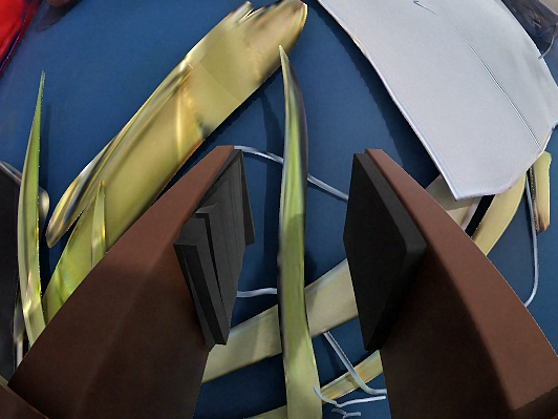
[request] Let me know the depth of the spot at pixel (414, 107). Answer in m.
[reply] 0.095 m
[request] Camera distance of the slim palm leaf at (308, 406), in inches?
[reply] 3.1 in
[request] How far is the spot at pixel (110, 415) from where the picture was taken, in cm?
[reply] 1.4 cm
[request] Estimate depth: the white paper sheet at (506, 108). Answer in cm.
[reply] 9.3 cm
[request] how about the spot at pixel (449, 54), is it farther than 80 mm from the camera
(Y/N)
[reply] Y
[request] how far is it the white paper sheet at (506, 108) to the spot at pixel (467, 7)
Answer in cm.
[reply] 8.3 cm
